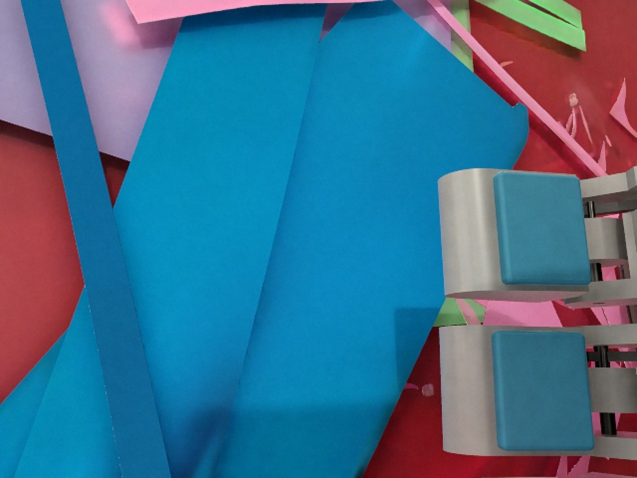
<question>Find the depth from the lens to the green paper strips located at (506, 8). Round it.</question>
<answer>10 inches</answer>
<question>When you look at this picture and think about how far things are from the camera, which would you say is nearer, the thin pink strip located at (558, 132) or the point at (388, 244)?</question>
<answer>The point at (388, 244)</answer>
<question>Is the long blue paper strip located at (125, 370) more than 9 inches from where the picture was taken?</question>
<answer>No</answer>
